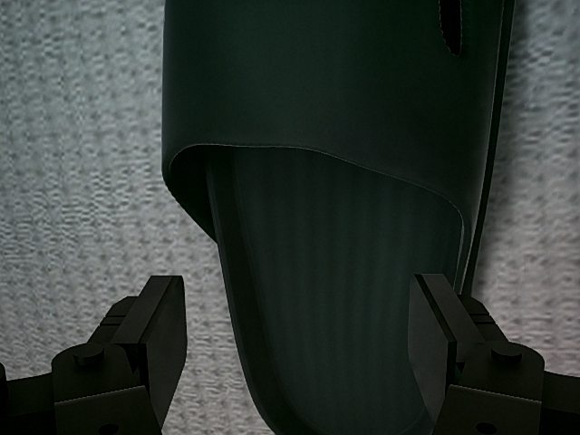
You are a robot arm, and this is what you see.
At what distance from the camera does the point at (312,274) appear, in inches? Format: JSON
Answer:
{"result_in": 11}
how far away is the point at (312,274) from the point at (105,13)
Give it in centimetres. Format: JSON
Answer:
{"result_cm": 14}
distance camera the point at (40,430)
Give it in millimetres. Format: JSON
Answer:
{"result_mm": 106}
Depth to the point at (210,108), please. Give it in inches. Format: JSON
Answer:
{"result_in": 8}
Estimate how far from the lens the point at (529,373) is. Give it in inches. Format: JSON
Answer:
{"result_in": 4}
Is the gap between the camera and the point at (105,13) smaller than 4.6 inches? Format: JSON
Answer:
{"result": false}
